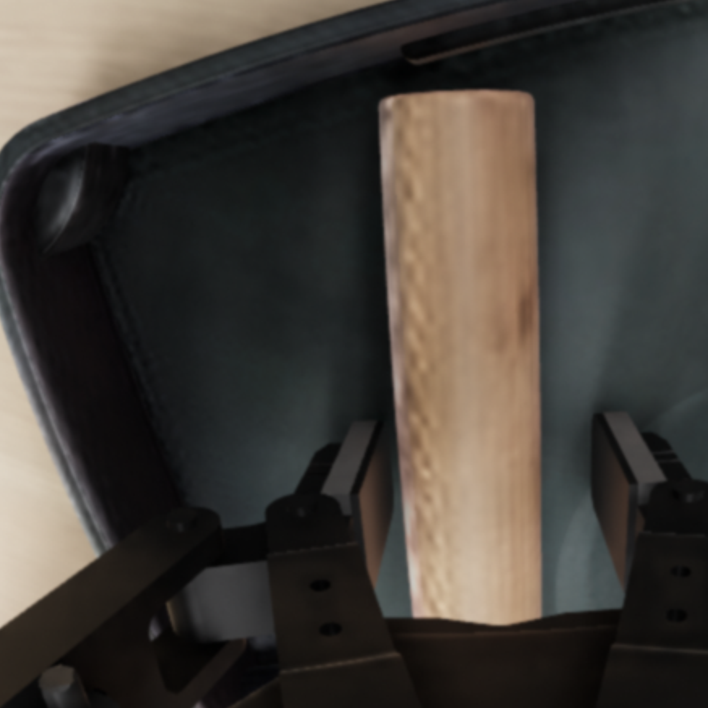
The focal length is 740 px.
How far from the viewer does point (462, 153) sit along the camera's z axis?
0.113 metres

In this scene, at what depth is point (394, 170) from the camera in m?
0.121

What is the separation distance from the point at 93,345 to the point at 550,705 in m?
0.116

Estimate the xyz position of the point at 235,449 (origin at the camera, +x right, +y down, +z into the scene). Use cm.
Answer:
(-2.7, 2.1, 16.5)

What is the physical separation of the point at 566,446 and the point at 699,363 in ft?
0.110

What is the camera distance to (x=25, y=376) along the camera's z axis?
0.132 metres

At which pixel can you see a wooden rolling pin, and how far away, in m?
(457, 172), 0.114 m

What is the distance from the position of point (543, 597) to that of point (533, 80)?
0.116 metres

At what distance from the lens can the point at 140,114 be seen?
12.0cm

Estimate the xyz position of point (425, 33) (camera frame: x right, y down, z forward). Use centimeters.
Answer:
(1.1, -5.4, 11.6)

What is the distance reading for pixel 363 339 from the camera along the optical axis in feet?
0.504

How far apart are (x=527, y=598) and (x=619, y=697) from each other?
0.276ft

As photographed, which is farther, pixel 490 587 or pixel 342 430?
pixel 342 430

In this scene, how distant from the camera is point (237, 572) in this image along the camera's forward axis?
4.36 inches

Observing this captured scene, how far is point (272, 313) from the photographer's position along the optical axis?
15.5 cm

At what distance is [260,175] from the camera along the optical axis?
0.482 feet
